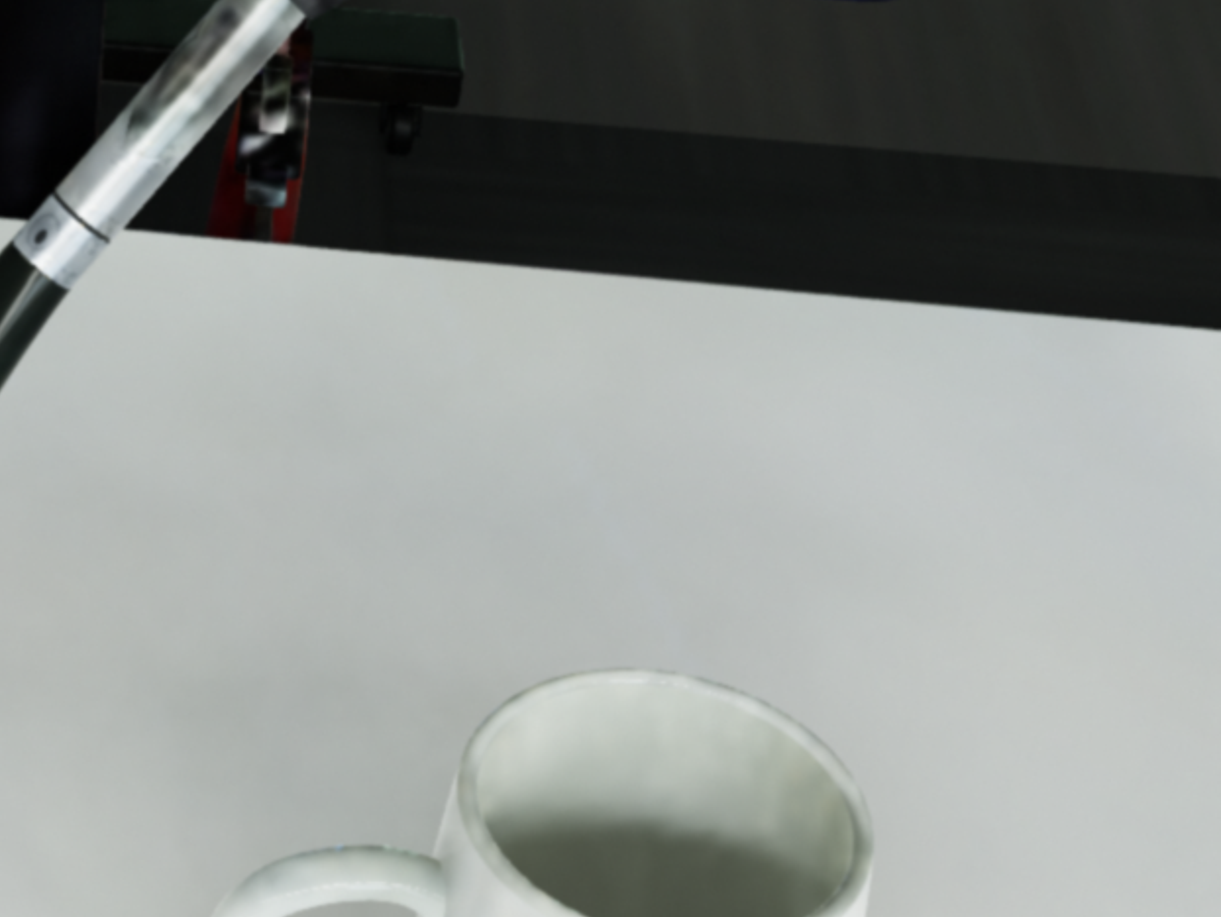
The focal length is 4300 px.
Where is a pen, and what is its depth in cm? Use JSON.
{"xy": [252, 10], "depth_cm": 84.6}
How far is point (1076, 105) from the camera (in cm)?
272.3
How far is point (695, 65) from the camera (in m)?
2.714
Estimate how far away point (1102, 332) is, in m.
1.233
